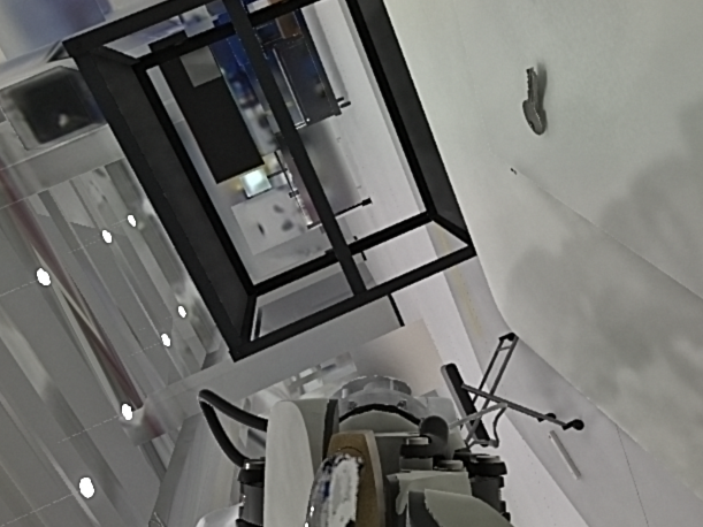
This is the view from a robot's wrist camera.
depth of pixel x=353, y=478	8 cm
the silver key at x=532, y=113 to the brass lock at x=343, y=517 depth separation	18 cm
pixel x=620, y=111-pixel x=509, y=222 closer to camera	Pixel x=620, y=111
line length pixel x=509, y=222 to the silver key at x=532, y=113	15 cm
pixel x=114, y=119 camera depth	121 cm
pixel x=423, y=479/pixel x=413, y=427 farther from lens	Pixel x=413, y=427
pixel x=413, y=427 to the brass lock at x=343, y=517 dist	16 cm
